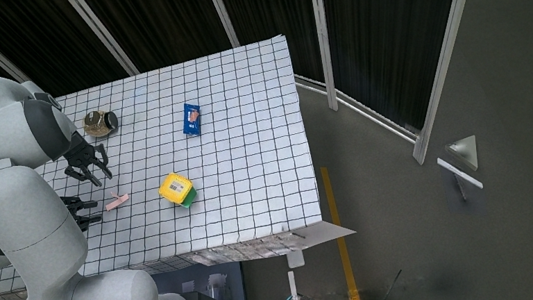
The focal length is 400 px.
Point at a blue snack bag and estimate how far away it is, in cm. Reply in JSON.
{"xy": [189, 111], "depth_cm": 131.3}
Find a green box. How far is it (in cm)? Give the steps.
Pixel: (188, 202)
Edges: (183, 206), (195, 189)
Apparent size = √((195 - 183)² + (206 - 189)²) = 21 px
Actual size ≈ 5.7 cm
Distance = focal length × actual size / apparent size = 400 × 5.7 / 21 = 108.6 cm
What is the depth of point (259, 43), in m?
1.431
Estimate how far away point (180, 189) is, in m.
1.146
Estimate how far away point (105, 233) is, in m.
1.213
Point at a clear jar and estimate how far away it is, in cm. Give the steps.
Pixel: (90, 126)
Edges: (92, 111), (98, 136)
Apparent size = √((98 - 92)² + (136 - 111)²) = 26 px
Actual size ≈ 8.5 cm
Distance = focal length × actual size / apparent size = 400 × 8.5 / 26 = 130.8 cm
